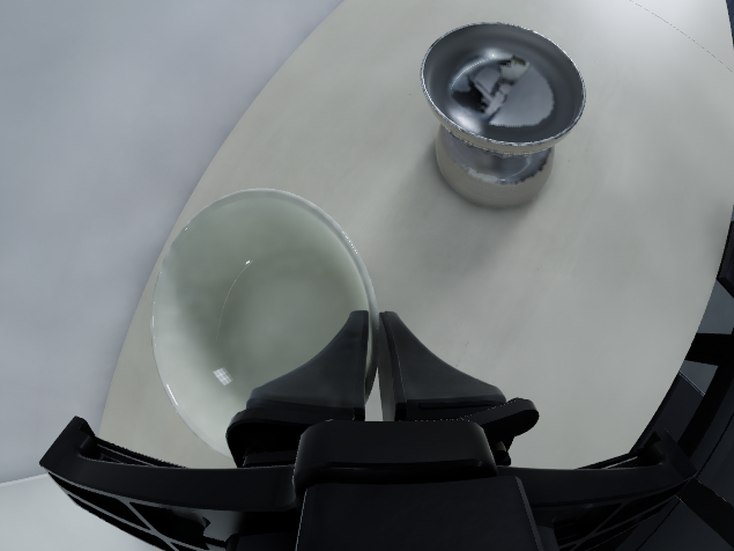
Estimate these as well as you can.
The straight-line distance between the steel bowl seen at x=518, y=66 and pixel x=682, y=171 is 26.6 centimeters.
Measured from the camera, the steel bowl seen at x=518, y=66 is 24.2 centimeters away.
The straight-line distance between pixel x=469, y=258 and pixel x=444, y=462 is 31.9 centimeters.
